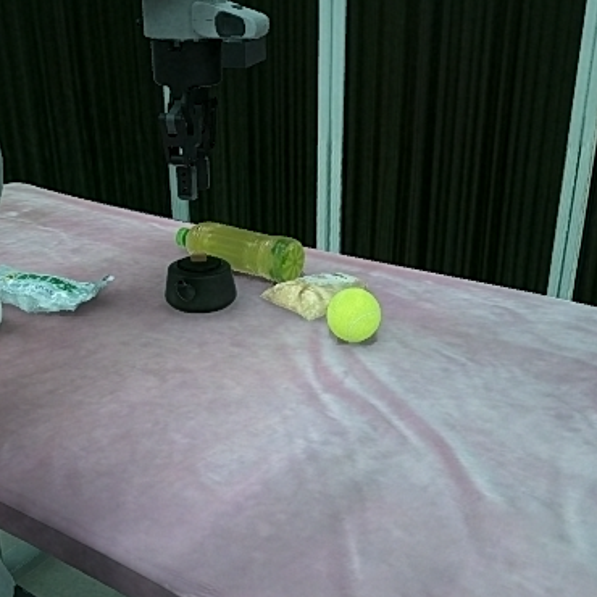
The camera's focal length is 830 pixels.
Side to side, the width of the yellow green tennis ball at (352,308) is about 0.064 metres.
